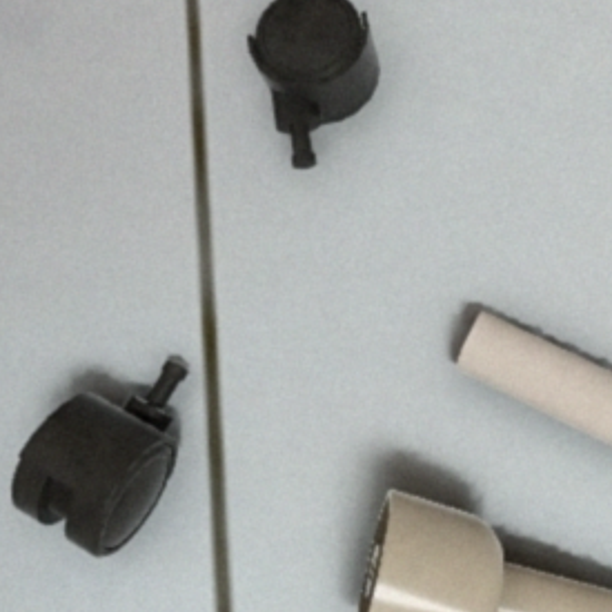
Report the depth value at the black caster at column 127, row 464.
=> 9.6 inches
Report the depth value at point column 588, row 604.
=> 8.7 inches
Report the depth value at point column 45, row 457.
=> 9.7 inches
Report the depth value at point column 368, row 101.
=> 11.1 inches
